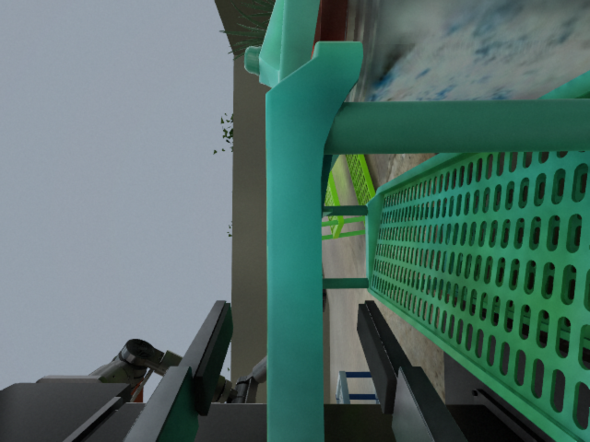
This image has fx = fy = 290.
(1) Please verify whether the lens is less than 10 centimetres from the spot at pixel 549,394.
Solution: No.
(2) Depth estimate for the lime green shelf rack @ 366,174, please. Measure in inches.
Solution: 55 inches.
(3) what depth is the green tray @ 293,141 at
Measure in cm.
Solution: 12 centimetres.
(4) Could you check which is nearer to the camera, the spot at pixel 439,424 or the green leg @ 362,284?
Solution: The spot at pixel 439,424.
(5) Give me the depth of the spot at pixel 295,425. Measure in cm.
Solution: 12 centimetres.
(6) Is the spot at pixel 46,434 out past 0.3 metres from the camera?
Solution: Yes.
